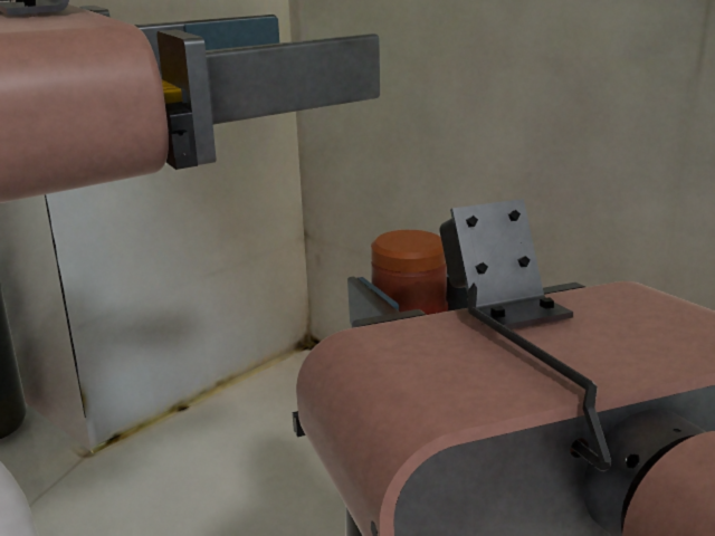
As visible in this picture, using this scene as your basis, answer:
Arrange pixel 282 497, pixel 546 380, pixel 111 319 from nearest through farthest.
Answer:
pixel 546 380 < pixel 282 497 < pixel 111 319

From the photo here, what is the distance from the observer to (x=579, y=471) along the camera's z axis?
20.3cm

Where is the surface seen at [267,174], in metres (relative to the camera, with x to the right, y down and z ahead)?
(-0.085, -0.088, 0.752)

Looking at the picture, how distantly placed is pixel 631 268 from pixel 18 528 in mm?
426

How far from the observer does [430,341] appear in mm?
245

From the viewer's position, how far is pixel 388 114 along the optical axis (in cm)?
68.2

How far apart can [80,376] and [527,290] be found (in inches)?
19.35

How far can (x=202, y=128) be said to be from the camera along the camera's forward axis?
9.40 inches

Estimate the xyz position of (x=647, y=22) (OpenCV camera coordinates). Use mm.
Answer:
(186, -158, 510)

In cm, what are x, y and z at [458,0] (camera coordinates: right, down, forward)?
(7.6, -20.2, 60.0)

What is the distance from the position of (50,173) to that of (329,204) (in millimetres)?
552

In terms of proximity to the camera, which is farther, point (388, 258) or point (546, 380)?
point (388, 258)

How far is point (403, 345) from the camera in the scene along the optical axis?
9.55 inches

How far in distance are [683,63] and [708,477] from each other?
1.303 ft

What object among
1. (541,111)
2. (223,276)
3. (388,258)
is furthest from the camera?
(223,276)

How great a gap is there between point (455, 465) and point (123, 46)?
14.5 cm

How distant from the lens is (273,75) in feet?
0.873

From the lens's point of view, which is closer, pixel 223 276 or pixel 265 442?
pixel 265 442

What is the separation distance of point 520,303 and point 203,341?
524 millimetres

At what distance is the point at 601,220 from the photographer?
1.888 ft

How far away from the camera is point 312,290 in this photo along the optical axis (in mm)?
825

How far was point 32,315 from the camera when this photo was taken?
2.234ft

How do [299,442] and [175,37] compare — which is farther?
[299,442]
